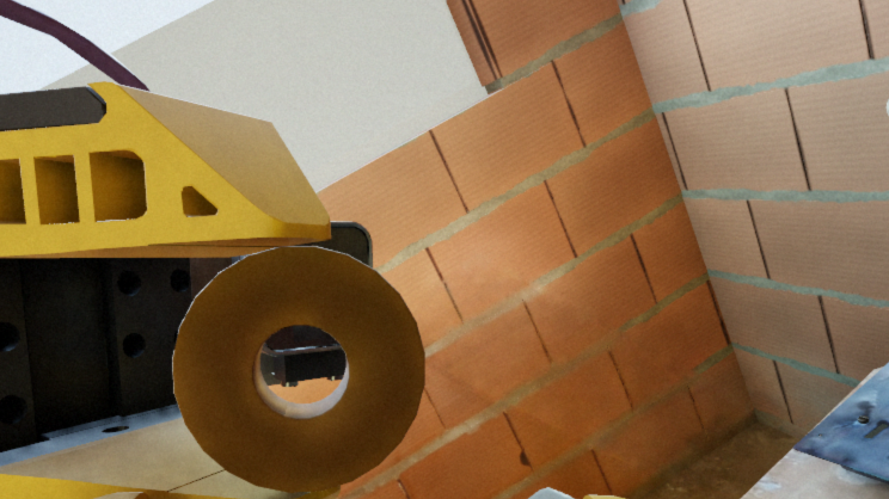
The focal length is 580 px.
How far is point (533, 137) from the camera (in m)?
1.220
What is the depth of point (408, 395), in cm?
8.7
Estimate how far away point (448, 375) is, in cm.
129.2
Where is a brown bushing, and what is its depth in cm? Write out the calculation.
Pixel: (225, 369)
Endpoints: (210, 457), (387, 280)
Apparent size = √((387 − 210)² + (457 − 280)²) = 250 px
Real size ≈ 3.7 cm
Distance = focal length × real size / apparent size = 580 × 3.7 / 250 = 8.6 cm
